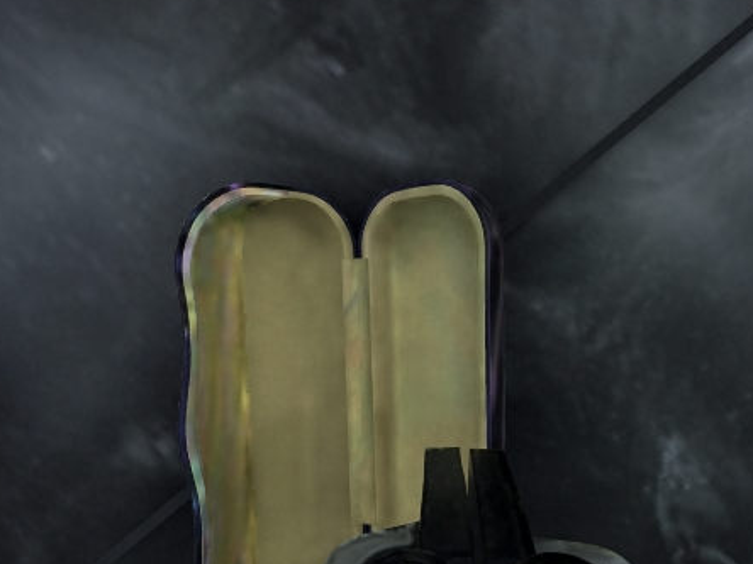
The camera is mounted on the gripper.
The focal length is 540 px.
Relative to the hand, does the spot at (72, 97) fall on the left or right? Tell me briefly.
The spot at (72, 97) is positioned to the gripper's left.

Give the lateral move that would center the gripper on the spot at (387, 407). Use a full sentence.
For the fingers to line up with the spot at (387, 407), the hand should shift 0.024 metres left.

How far must the fingertips go to be at the spot at (635, 275)? Use a full sentence.
The gap between the jaw tips and the spot at (635, 275) is about 0.138 metres.

What distance is the spot at (387, 407) from the camera at? Tell me briefly.
The camera depth at the spot at (387, 407) is 0.210 metres.

How far is the spot at (72, 97) from where the picture was taken? Use a full sentence.
The distance from the camera to the spot at (72, 97) is 0.206 metres.

For pointing straight at the spot at (72, 97), is the needed shift up or down in the camera frame? Use a full sentence.
In image space, the end effector points at the spot at (72, 97) after moving up.

